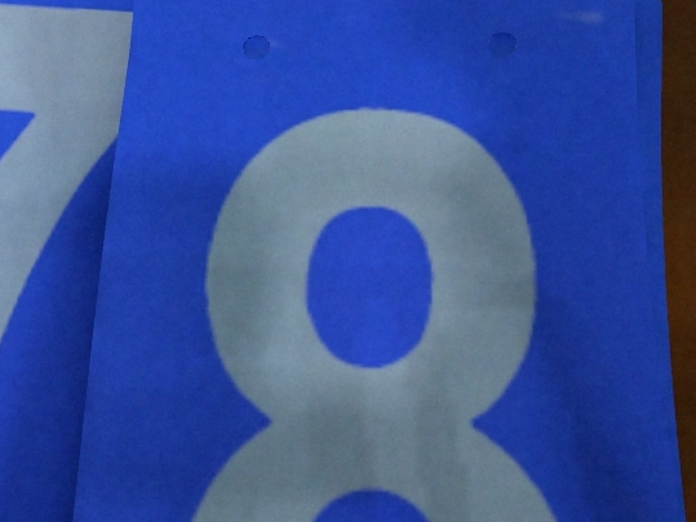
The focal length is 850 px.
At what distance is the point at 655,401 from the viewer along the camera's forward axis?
0.379 ft

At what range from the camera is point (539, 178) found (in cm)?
12.9

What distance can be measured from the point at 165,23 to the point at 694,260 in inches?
5.15

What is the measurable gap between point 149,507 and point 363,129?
0.06 m

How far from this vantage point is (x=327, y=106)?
0.438 ft

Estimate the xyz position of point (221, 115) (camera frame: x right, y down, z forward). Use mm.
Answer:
(-20, -22, 133)

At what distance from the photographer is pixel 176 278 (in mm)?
122

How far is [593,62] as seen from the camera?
137mm

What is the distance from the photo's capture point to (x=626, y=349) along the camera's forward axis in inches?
4.66

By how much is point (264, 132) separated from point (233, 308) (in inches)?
1.14

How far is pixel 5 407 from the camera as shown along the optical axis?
14.2 centimetres

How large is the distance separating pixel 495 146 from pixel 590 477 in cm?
5.0

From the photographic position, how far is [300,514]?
0.11 metres

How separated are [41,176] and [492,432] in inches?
3.92

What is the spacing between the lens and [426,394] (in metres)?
0.12

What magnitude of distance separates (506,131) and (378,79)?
0.070 feet

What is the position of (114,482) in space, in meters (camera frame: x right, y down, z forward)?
(-0.031, 0.029, 0.109)

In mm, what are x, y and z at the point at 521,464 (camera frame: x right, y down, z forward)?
(23, 27, 111)
